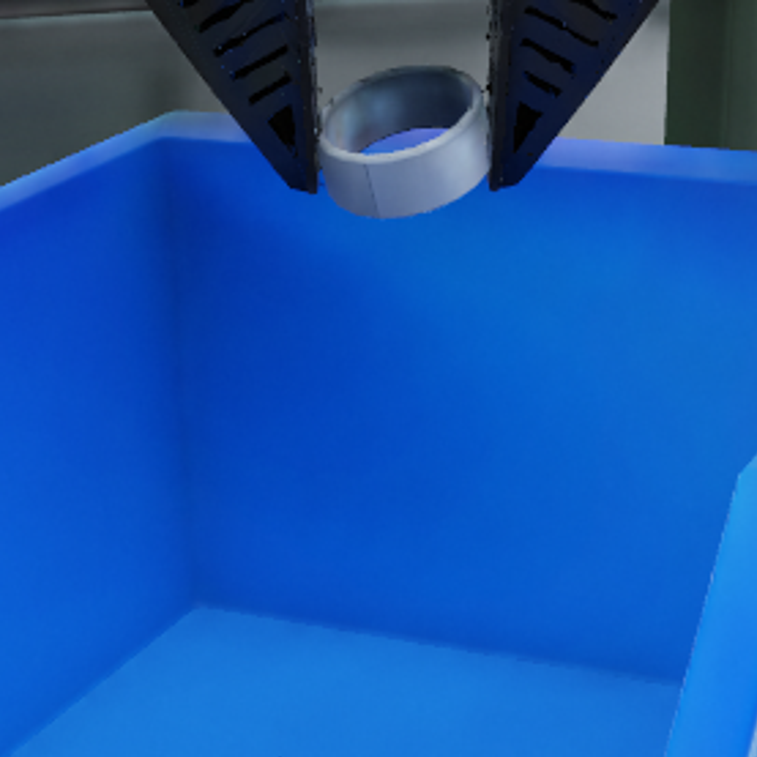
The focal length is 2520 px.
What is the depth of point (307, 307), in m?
0.33
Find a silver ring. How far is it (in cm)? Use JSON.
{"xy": [362, 181], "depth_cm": 25.6}
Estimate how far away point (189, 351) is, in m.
0.34
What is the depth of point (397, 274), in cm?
31.9
